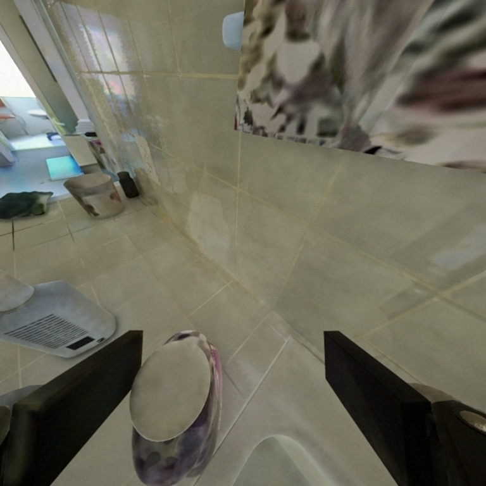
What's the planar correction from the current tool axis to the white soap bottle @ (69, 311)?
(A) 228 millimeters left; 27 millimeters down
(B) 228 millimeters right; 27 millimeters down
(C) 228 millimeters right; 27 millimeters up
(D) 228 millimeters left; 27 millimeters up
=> A
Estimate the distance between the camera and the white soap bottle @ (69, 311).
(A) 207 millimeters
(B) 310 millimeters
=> A
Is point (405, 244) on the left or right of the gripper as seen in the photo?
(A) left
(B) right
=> B
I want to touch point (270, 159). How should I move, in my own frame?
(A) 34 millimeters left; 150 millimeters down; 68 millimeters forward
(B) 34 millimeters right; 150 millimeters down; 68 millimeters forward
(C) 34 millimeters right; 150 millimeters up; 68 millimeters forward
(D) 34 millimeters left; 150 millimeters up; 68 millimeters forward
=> C
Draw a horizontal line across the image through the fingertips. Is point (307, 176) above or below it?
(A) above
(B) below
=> A
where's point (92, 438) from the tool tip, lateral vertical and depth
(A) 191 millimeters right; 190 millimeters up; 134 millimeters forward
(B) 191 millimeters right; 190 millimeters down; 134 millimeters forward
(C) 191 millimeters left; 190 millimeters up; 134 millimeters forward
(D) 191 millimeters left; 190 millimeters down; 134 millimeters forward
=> D
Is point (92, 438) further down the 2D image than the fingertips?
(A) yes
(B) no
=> A
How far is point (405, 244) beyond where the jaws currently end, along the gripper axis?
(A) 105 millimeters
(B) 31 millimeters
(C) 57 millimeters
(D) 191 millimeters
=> B
